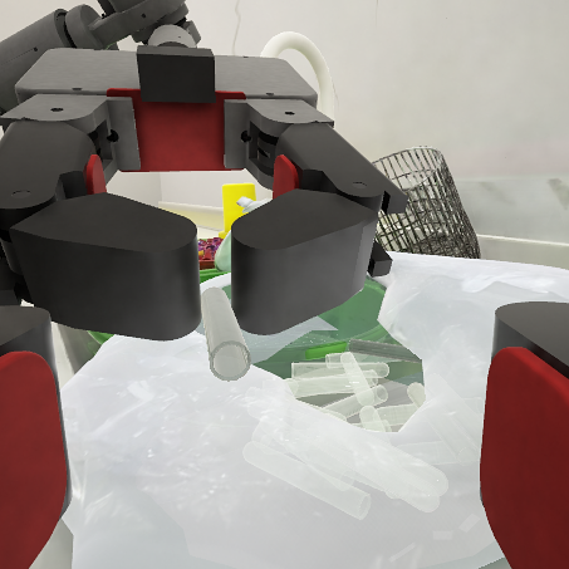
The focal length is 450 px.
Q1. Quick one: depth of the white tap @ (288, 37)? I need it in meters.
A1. 0.613

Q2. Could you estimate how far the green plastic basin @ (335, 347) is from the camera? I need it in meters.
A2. 0.373

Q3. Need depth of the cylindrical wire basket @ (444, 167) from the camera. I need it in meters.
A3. 0.517

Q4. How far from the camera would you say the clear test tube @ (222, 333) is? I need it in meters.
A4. 0.132

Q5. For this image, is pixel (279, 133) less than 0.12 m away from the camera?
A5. no

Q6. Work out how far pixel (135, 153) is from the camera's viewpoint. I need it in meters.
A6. 0.271

